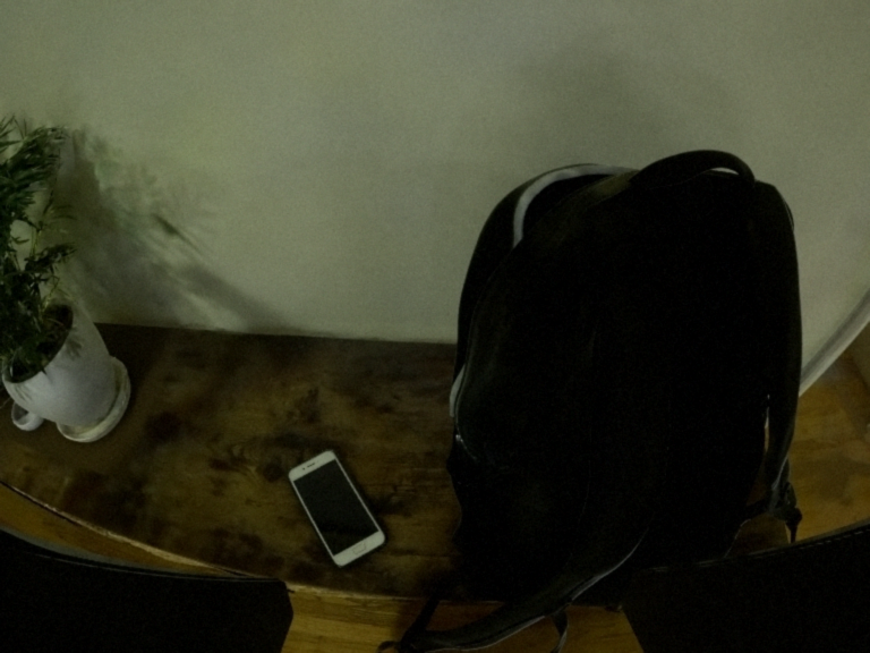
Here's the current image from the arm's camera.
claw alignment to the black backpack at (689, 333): Right: 210 millimetres; up: 12 millimetres
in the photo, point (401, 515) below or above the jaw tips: Above
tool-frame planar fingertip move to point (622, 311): Right: 101 millimetres; up: 41 millimetres
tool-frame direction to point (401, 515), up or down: Down
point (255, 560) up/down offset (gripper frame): Down: 264 millimetres
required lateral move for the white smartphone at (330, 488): Left
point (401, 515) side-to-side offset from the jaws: Left: 44 millimetres
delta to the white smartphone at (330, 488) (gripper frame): Left: 129 millimetres; down: 194 millimetres; forward: 362 millimetres
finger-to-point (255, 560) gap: 447 millimetres
